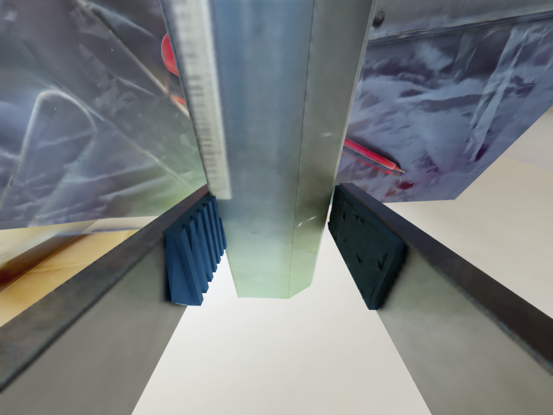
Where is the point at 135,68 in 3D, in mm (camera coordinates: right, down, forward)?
(-124, -123, 147)

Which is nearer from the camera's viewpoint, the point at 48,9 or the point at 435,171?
the point at 48,9

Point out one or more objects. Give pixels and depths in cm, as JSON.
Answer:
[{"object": "red handled long screwdriver", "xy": [391, 166], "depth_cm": 19.1}]

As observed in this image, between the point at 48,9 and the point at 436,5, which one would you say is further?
the point at 48,9

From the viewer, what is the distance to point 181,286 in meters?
0.040

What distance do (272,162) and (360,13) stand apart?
0.121 feet

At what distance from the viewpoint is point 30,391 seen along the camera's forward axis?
0.054 ft

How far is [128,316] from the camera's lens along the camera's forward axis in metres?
0.027

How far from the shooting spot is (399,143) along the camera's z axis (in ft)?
0.603

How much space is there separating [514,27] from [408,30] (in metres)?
0.110

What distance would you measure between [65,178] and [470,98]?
0.458 m

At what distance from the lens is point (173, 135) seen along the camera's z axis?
0.179 meters

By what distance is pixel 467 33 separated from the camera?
0.134m

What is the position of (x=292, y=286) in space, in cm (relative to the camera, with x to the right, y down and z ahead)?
(0.9, 4.2, 8.9)

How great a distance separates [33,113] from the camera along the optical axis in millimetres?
168

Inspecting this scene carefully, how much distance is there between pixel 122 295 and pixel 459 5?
0.675 ft

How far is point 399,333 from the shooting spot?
0.036 m

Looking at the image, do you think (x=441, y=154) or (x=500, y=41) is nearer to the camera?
(x=500, y=41)
